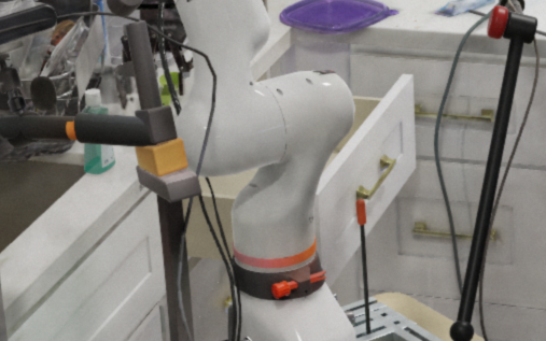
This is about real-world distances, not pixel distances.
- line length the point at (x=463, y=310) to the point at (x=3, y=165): 0.82 m
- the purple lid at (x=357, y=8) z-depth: 3.78 m
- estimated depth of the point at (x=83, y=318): 3.04 m
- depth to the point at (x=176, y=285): 2.47 m
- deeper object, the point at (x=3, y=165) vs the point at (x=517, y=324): the point at (x=517, y=324)
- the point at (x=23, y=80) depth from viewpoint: 3.19 m
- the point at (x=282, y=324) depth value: 2.79 m
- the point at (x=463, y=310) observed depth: 2.90 m
